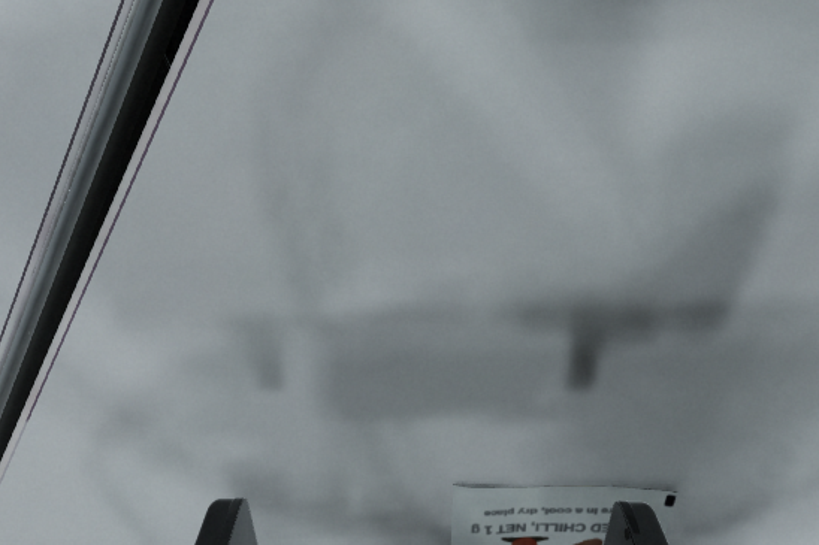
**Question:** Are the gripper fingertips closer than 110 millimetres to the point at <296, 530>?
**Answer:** yes

